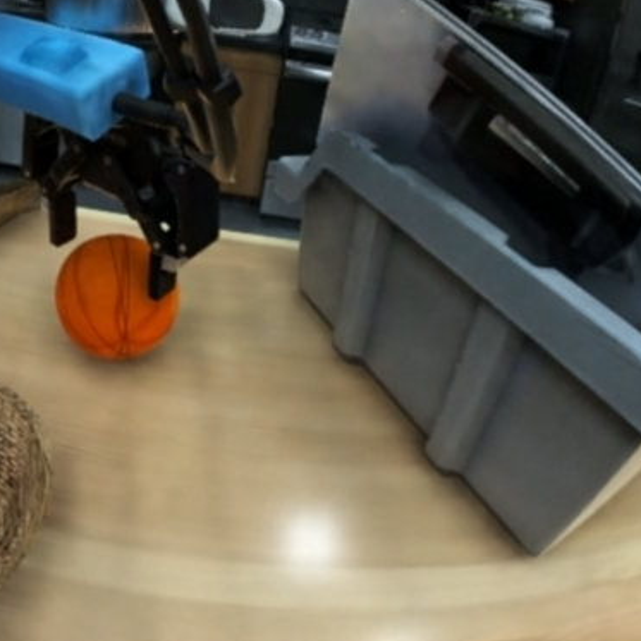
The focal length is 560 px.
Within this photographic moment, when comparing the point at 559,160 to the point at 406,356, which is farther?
the point at 406,356

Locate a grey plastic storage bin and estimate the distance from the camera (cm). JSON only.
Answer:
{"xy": [423, 317], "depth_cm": 35.4}

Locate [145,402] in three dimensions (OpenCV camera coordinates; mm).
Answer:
(-115, 58, 363)

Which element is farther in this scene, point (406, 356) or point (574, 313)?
point (406, 356)

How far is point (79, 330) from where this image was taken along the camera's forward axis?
0.346 m

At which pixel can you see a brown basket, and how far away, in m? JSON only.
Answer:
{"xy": [31, 476], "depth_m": 0.255}

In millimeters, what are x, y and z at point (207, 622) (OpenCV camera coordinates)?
(-53, 156, 256)

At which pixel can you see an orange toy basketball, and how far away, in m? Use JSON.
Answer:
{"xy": [122, 308], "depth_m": 0.340}

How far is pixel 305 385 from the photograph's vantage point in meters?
0.411

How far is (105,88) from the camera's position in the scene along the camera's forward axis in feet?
0.585

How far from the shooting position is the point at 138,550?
0.279 m

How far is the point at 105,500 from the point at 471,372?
0.218 m

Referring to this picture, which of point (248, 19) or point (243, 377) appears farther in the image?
point (243, 377)

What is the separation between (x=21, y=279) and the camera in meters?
0.427

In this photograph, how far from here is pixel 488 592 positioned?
29.7 cm

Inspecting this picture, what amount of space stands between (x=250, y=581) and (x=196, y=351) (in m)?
0.187

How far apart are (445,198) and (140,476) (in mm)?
239

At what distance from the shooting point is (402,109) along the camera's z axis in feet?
1.099

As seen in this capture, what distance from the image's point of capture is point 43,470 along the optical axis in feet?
0.787
